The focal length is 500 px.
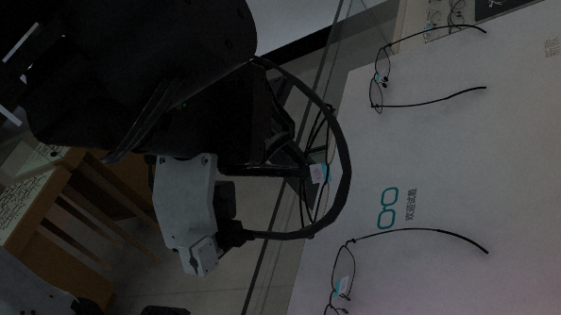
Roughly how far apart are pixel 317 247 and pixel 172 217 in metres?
0.284

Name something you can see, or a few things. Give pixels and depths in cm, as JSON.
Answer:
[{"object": "spectacles", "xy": [319, 174], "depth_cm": 48.1}]

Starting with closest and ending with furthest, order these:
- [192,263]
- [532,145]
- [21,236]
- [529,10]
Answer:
[192,263] → [532,145] → [529,10] → [21,236]

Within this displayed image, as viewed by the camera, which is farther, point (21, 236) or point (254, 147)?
point (21, 236)

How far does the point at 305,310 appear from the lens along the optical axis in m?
0.538

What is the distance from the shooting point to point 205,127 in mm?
310

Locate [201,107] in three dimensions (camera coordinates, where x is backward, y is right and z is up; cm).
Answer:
(-30.4, -4.9, 3.1)

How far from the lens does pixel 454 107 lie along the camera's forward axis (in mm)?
613

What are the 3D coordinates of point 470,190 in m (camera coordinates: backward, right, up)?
(-0.520, 0.193, -0.033)

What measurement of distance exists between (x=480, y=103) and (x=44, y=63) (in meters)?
0.491

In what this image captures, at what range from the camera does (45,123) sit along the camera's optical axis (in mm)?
249

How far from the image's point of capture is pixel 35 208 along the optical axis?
6.522 ft

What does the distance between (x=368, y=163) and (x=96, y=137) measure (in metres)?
0.432

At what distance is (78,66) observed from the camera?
23.1 centimetres

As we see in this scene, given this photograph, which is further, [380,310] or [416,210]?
[416,210]

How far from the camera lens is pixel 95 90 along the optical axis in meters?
0.226

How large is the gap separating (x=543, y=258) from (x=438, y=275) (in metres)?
0.089

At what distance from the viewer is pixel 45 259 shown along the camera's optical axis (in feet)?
6.555
